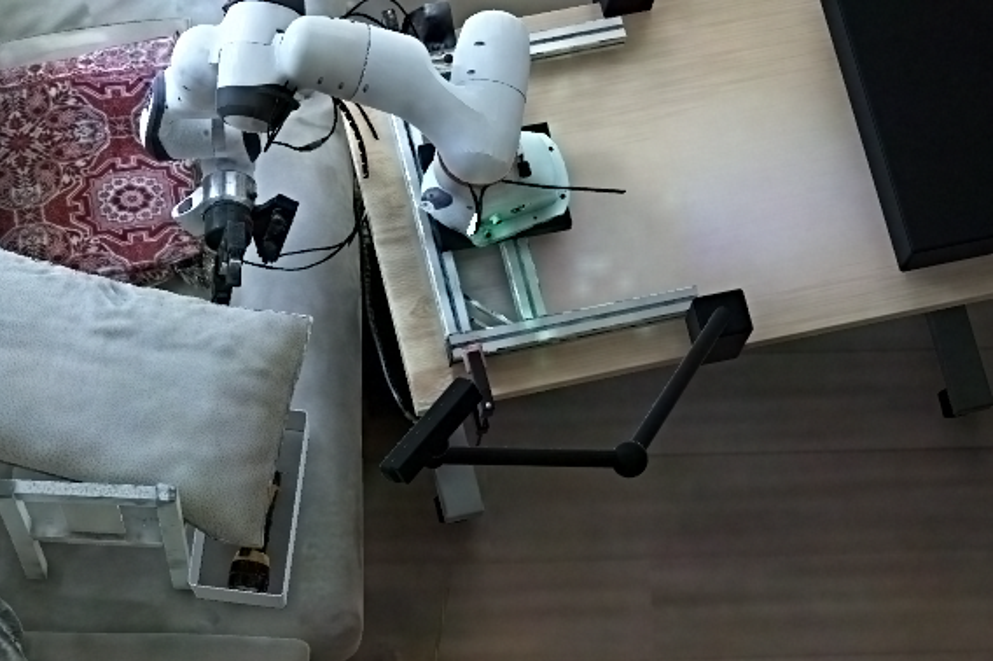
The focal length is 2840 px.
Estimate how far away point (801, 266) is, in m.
4.41
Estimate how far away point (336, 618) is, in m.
4.57
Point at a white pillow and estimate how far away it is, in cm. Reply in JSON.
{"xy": [130, 408], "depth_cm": 424.0}
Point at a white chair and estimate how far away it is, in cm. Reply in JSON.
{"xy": [42, 495], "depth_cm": 407.6}
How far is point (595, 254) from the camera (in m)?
4.39
